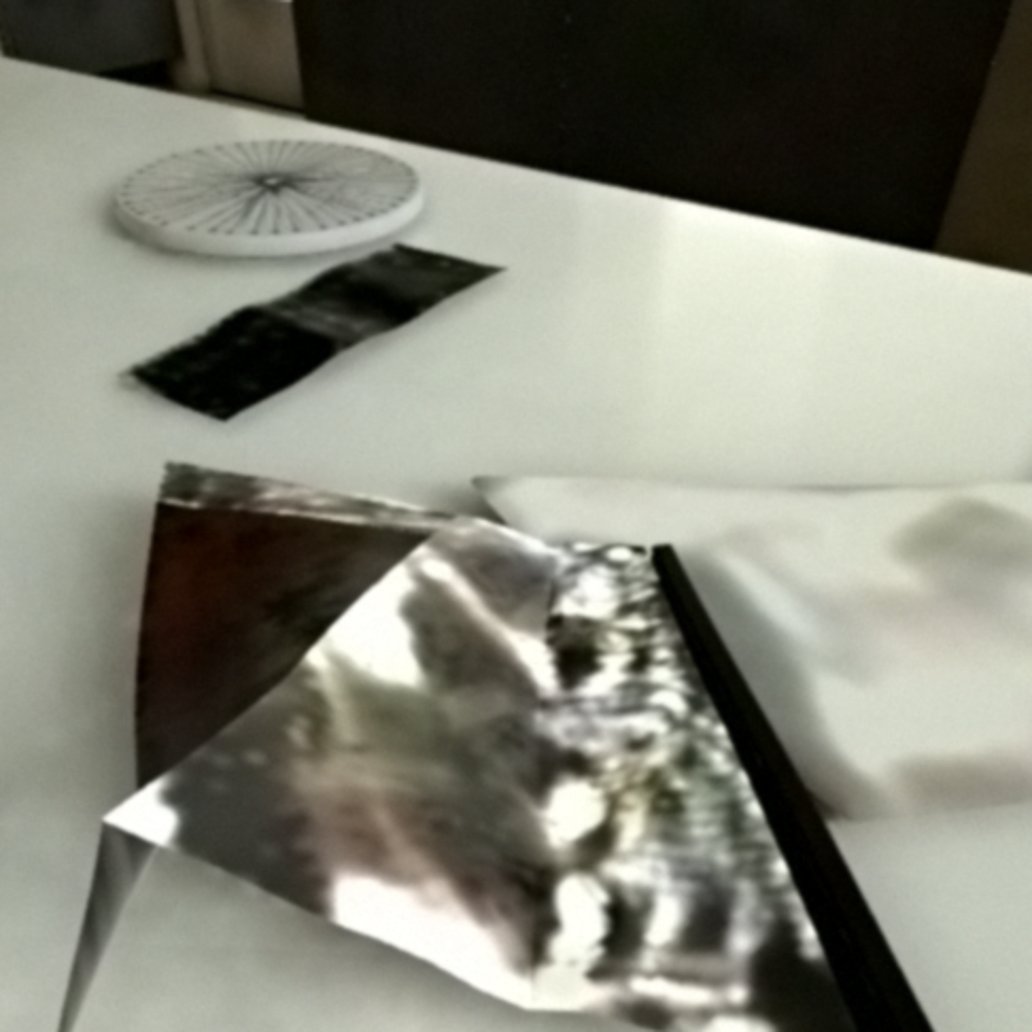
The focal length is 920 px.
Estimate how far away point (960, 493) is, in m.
0.19
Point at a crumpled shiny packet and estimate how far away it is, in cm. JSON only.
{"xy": [576, 799], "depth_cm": 12.1}
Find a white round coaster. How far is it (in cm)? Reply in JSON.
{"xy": [196, 187], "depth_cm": 31.0}
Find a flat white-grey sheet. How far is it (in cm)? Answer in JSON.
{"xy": [924, 708], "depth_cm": 14.9}
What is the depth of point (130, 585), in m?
0.17
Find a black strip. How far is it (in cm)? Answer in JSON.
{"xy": [258, 349], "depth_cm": 23.6}
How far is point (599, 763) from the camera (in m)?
0.13
